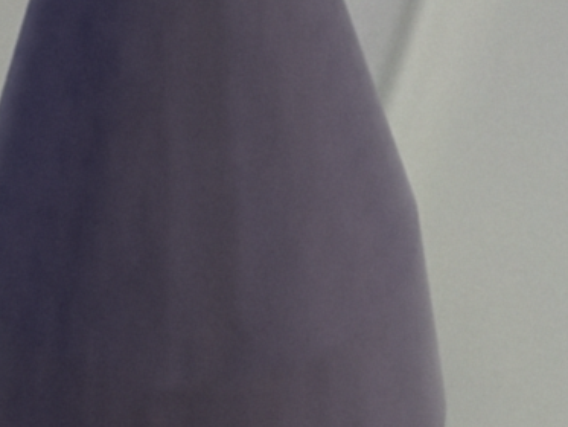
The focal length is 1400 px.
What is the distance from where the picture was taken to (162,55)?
0.139ft

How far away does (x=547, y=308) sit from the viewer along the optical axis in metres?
0.217

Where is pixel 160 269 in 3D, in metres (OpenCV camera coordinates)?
(-0.004, 0.002, 0.045)

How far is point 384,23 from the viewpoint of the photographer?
23.1 centimetres

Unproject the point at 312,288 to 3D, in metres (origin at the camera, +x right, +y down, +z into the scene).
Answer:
(0.001, 0.003, 0.047)

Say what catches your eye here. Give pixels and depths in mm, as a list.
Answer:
- light purple tapered cylinder [197,404]: 47 mm

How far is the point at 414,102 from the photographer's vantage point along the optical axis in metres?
0.227

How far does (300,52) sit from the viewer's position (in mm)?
44

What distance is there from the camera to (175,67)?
4.2 cm

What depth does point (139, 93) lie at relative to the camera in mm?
43

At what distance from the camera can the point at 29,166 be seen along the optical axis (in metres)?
0.046
